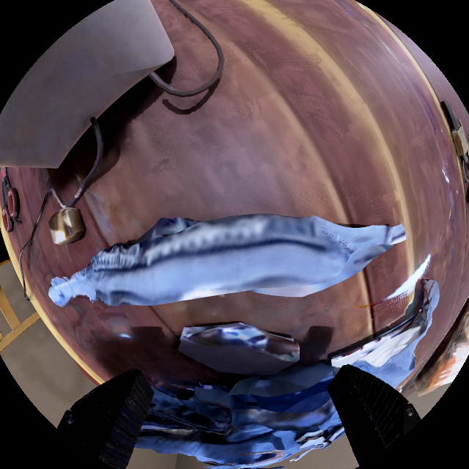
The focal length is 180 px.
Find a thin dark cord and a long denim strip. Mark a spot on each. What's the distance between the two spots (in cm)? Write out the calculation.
Thin dark cord: pixel (100, 154), depth: about 7.4 cm
Long denim strip: pixel (309, 242), depth: about 6.1 cm
Gap in the image plane: about 11.0 cm
Depth gap = 7.4 - 6.1 = 1.3 cm
Distance = sqrt(gap in the image plane^2 + depth gap^2) = sqrt(11.0^2 + 1.3^2) = 11.1 cm
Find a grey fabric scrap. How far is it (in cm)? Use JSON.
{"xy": [217, 352], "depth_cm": 11.1}
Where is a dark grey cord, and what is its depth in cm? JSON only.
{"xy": [160, 83], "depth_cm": 6.0}
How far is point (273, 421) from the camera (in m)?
0.068
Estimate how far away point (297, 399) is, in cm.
14.5
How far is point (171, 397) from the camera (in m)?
0.120
